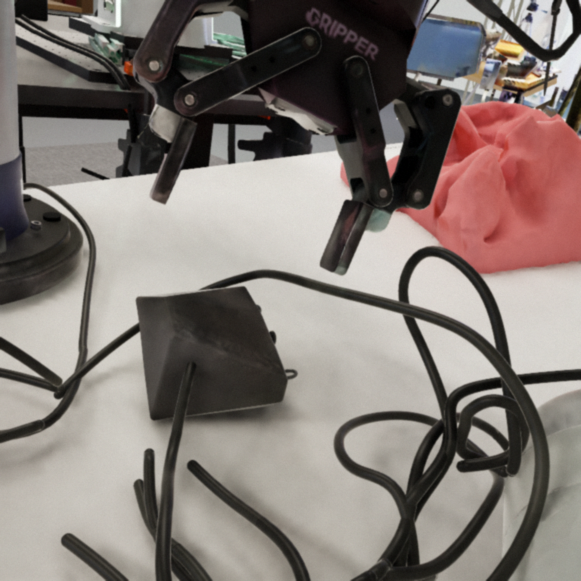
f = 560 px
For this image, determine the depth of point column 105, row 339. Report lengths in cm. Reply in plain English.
Point column 105, row 339 sits about 28.4 centimeters away.

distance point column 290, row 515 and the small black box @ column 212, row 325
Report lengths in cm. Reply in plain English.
8.0 centimeters

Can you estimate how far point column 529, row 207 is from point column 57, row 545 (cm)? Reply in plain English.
That's roughly 45.5 centimeters.

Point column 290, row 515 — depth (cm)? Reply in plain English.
It's 20.4 centimeters away.

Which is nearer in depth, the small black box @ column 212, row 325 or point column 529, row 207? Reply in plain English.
The small black box @ column 212, row 325 is closer.

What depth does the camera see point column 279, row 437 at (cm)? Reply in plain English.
It's roughly 24.0 centimeters from the lens.

